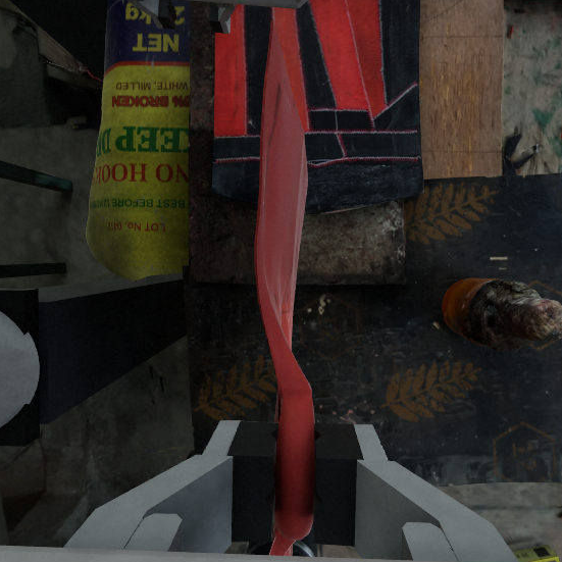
TCP correction for the orange bottle near column 481, row 315: 14.9cm to the right, 0.2cm up
tool tip to the orange bottle near column 481, row 315 along axis: 19.0cm
